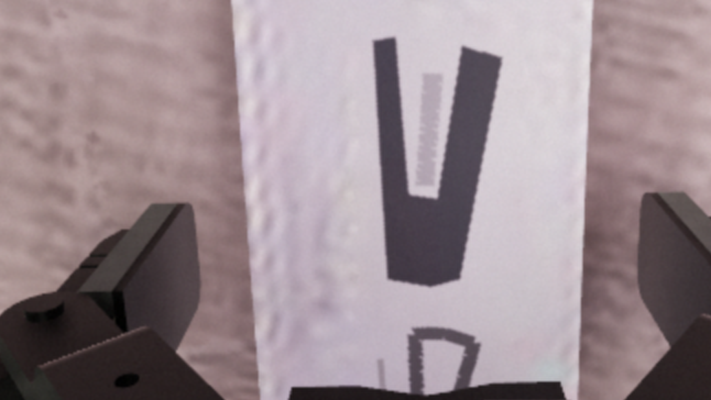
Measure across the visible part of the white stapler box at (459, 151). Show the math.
Real size ≈ 6.2 cm
Opposite edges: (242, 157), (586, 148)
Size in pixels = √((586 − 242)² + (157 − 148)²) = 344 px
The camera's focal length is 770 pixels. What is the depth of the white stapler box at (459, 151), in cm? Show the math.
Distance from the camera = focal length × real size ÷ size in pixels = 770 × 6.2 ÷ 344 = 13.9 cm
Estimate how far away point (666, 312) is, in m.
0.13
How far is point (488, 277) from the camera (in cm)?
14.3
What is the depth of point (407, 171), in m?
0.14
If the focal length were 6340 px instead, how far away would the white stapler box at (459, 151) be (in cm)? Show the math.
Distance from the camera = focal length × real size ÷ size in pixels = 6340 × 6.2 ÷ 344 = 114.3 cm
